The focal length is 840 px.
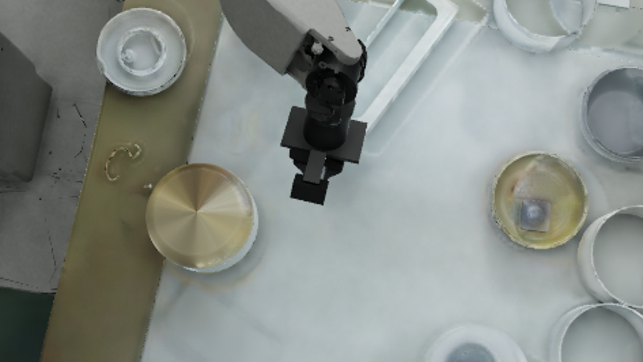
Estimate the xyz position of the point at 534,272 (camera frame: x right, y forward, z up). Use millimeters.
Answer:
(308, 1198, -133)

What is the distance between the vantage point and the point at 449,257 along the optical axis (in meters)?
1.203

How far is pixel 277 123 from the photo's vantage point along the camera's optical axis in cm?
124.0

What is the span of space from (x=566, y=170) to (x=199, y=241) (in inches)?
21.21

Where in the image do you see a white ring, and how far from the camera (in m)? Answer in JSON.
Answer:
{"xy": [587, 240], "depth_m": 1.167}

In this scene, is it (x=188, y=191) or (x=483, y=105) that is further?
(x=483, y=105)

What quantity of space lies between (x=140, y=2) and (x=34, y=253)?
42.4cm

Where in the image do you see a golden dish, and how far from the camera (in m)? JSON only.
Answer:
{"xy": [528, 199], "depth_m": 1.214}

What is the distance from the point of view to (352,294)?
119.5cm

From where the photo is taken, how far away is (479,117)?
124.0 cm

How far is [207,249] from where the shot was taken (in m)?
1.081

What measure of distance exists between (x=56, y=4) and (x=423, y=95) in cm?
63.1

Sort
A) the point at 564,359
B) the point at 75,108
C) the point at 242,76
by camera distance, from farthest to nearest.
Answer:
the point at 75,108 > the point at 242,76 > the point at 564,359

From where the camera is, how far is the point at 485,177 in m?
1.224

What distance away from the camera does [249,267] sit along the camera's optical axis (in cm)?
120.2

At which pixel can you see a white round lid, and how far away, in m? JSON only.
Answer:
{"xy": [137, 55], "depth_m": 1.261}

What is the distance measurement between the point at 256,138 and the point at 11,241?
16.86 inches

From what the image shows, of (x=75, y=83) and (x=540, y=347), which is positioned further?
(x=75, y=83)

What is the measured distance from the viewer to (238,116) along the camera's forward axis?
124.2cm

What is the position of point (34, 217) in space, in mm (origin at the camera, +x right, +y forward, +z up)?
(-451, 1333, -57)
